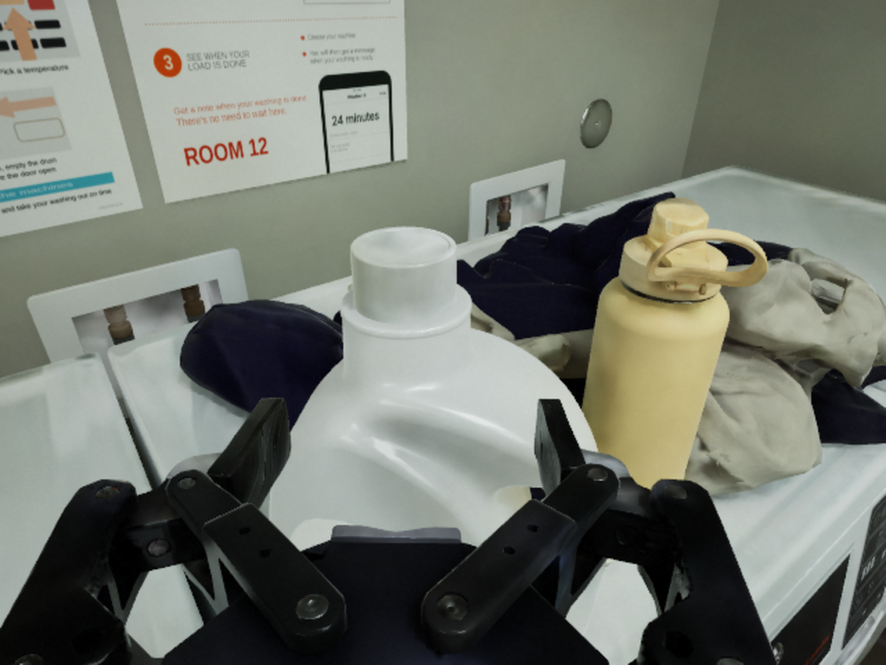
which direction should the robot hand go, and how much, to face the point at (665, 214) straight on
In meters, please. A rough figure will do. Format: JSON Positive means right and up.

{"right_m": 0.16, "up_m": 0.01}

How much approach distance remains between the fingertips and the point at (699, 294)? In meters, please. A rough figure will do. Format: JSON

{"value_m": 0.17}

from the fingertips, is the point at (864, 347) under 0.9 m away
Format: JSON

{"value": true}

